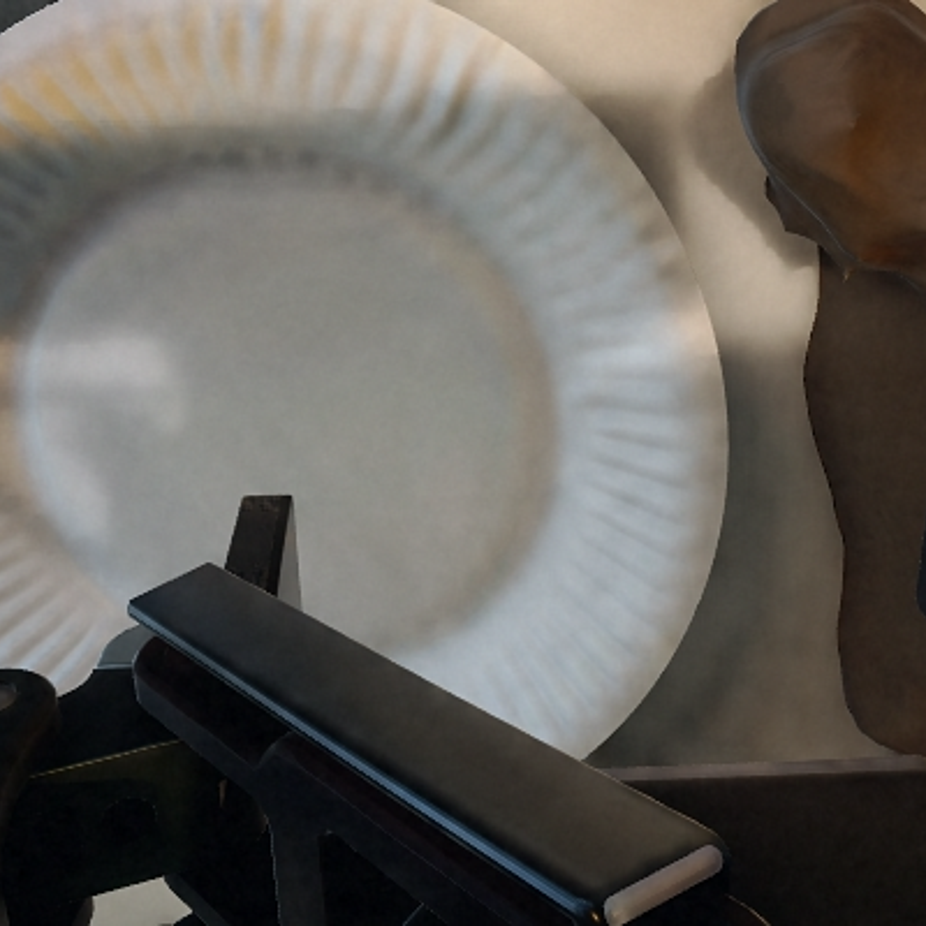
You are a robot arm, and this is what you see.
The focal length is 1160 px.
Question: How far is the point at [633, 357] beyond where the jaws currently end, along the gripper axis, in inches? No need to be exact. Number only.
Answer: 4

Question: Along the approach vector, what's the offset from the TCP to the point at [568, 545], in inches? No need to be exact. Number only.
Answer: 5

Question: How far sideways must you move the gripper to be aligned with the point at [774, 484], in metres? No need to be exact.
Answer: right: 0.07

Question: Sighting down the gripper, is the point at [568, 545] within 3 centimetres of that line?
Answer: no

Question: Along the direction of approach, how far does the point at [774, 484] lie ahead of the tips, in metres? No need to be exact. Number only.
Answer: 0.11

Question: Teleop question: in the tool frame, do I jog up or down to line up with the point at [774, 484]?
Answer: down

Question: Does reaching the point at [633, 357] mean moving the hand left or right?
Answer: right

